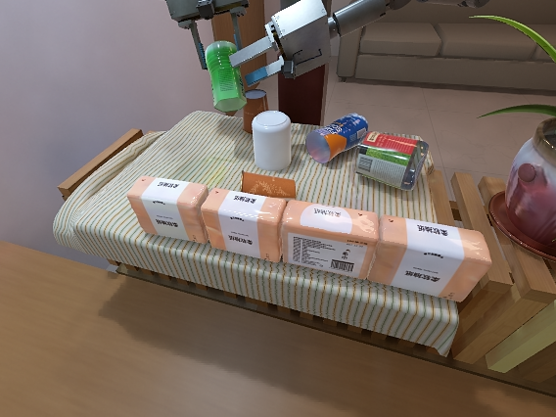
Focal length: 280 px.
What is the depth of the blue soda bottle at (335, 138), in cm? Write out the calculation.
Actual size ≈ 13.4 cm
Edges: (308, 152), (367, 122)
Apparent size = √((367 - 308)² + (152 - 122)²) = 66 px
Depth = focal length × actual size / apparent size = 280 × 13.4 / 66 = 56.8 cm
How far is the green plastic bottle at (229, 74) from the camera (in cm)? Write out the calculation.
Actual size ≈ 5.9 cm
Edges: (210, 78), (240, 73)
Apparent size = √((240 - 210)² + (78 - 73)²) = 30 px
Depth = focal length × actual size / apparent size = 280 × 5.9 / 30 = 55.1 cm
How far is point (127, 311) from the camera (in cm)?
66.5
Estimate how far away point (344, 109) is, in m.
2.38
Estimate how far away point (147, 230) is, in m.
0.44
